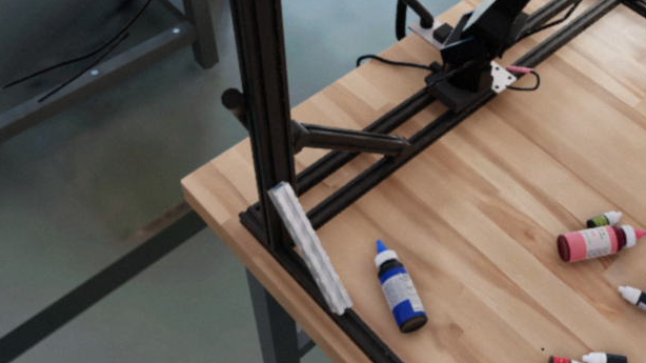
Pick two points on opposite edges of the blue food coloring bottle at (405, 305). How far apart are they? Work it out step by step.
Real size: about 8.7 cm
Opposite edges: (387, 260), (416, 330)
Size in the image = sqrt((416 - 387)^2 + (330 - 260)^2) = 76 px
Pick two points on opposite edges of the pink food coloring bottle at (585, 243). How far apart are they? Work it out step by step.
Real size: about 8.8 cm
Opposite edges: (557, 249), (625, 236)
Size in the image = sqrt((625 - 557)^2 + (249 - 236)^2) = 69 px
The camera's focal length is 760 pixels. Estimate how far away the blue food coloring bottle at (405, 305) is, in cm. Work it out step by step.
Distance from the camera = focal length * real size / size in the image = 760 * 8.7 / 76 = 87.0 cm
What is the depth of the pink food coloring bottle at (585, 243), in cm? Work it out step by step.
Distance from the camera = focal length * real size / size in the image = 760 * 8.8 / 69 = 96.9 cm
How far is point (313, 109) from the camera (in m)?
1.098
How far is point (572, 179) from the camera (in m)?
1.051
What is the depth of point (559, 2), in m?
1.276
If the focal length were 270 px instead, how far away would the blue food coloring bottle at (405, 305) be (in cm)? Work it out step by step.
Distance from the camera = focal length * real size / size in the image = 270 * 8.7 / 76 = 30.9 cm
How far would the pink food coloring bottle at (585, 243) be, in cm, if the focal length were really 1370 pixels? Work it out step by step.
Distance from the camera = focal length * real size / size in the image = 1370 * 8.8 / 69 = 174.7 cm
